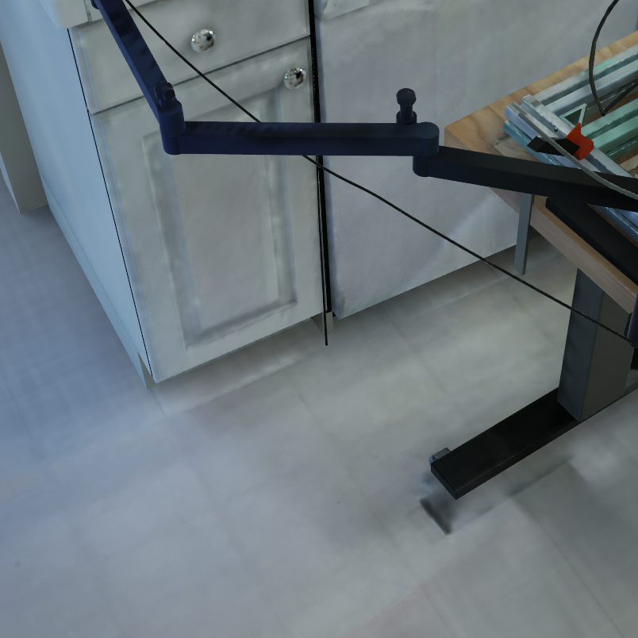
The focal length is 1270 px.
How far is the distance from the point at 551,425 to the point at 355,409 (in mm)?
348

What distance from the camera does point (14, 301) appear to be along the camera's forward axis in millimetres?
2411

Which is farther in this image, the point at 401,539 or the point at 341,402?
the point at 341,402

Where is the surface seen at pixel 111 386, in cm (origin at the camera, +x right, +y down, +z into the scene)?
(-37.2, 12.2, 227.1)

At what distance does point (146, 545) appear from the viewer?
2.064 metres

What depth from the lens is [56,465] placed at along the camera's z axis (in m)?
2.170

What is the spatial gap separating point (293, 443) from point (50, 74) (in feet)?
2.444

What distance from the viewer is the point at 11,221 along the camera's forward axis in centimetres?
254.5

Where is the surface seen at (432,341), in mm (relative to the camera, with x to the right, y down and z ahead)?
(207, 41, 2303)

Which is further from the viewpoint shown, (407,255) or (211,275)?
(407,255)

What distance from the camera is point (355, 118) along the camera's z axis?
1891 millimetres

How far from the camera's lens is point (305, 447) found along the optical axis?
7.119 ft

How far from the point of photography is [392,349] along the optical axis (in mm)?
2296

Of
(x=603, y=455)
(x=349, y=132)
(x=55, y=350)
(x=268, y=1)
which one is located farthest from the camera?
(x=55, y=350)

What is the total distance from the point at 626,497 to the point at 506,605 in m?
0.284

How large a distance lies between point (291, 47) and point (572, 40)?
0.511m

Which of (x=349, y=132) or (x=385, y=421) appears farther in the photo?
(x=385, y=421)

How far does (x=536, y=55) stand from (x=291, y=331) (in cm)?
68.3

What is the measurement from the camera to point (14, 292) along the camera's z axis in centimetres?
242.5

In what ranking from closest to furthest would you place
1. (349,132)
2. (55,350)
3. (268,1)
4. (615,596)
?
1. (349,132)
2. (268,1)
3. (615,596)
4. (55,350)

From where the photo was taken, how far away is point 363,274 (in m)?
2.160

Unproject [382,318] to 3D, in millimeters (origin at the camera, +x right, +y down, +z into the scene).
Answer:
(118, -1, 2343)

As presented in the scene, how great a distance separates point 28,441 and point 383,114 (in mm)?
849
